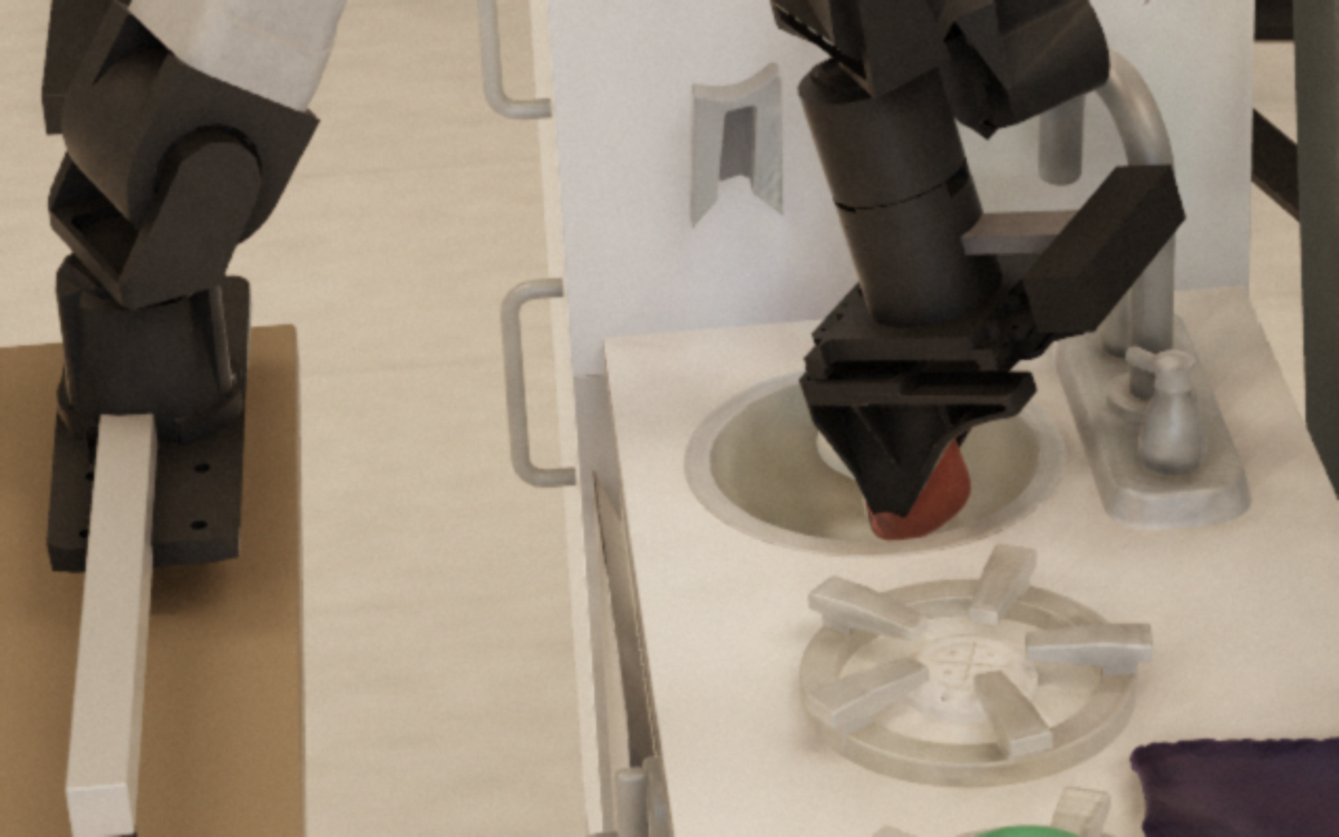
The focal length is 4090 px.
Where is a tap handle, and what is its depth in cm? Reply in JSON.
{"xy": [1174, 440], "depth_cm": 168.6}
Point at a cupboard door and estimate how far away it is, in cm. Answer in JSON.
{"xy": [630, 710], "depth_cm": 171.3}
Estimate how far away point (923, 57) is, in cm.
159.8
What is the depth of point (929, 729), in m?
1.57
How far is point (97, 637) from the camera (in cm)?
138.3
